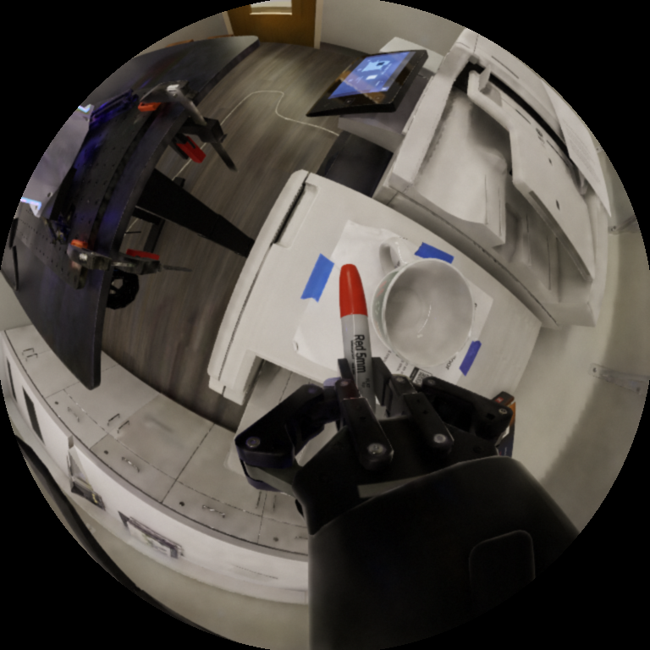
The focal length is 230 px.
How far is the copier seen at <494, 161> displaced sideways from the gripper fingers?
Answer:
Should be 278 mm to the right.
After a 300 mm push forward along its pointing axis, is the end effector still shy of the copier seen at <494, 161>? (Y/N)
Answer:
N.
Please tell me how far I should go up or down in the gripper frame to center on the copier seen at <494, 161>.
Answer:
It's 292 mm up.
